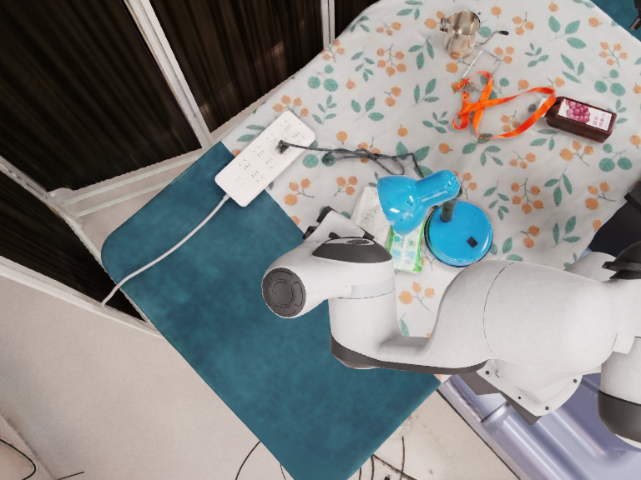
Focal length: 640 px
**Question:** So how far away from us is the grape juice bottle at (x=561, y=113) in this picture in m? Leave out the unit.
**Answer:** 1.38

**Question:** what depth is the silver metal pitcher at (x=457, y=30) at
I need it in m. Leave out the unit.
**Answer:** 1.50

**Question:** Depth reading at the orange lanyard at (x=469, y=108) in m? Leave out the unit.
**Answer:** 1.44

**Question:** Work out how far the blue desk lamp at (x=403, y=202) is from the camera's viewpoint. I need it in m. Leave out the unit.
**Answer:** 1.14

